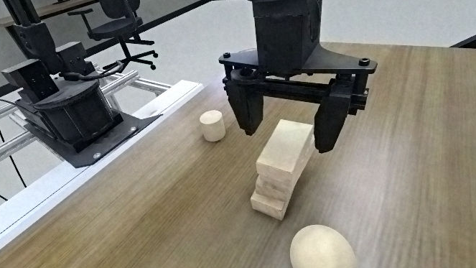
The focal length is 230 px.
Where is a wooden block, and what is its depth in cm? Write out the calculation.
Location: (286, 152)
Edges: (267, 142), (303, 156)
Apparent size = sqrt((303 - 267)^2 + (156 - 142)^2) = 39 px
Physical size: about 3.2 cm
Depth = focal length * physical size / apparent size = 230 * 3.2 / 39 = 18.9 cm
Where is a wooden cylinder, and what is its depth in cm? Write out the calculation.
Location: (211, 117)
Edges: (209, 110), (216, 140)
Apparent size = sqrt((216 - 209)^2 + (140 - 110)^2) = 31 px
Physical size: about 4.1 cm
Depth = focal length * physical size / apparent size = 230 * 4.1 / 31 = 30.4 cm
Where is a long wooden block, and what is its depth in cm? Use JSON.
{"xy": [263, 205], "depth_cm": 20.8}
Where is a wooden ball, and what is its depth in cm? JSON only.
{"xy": [310, 256], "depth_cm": 14.7}
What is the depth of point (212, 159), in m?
0.284
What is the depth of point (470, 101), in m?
0.280
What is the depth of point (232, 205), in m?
0.229
